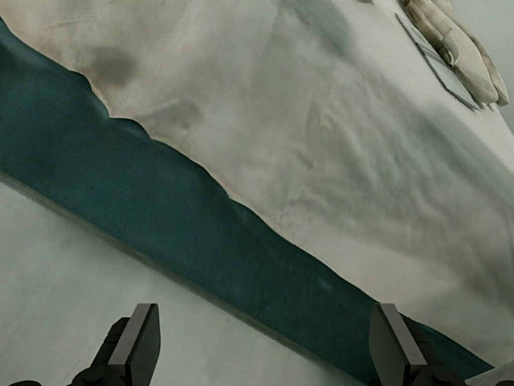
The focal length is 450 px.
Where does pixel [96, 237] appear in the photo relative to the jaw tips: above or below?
above
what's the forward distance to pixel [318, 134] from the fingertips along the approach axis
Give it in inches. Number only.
14.5
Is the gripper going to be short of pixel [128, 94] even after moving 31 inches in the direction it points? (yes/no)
no
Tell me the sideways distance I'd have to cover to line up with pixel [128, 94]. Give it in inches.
5.9 left
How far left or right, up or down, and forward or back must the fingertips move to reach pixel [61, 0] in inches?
8.3 left, 6.0 up, 14.3 forward
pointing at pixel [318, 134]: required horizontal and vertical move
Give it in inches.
2.7 right, 0.3 up
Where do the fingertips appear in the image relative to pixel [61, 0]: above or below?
below
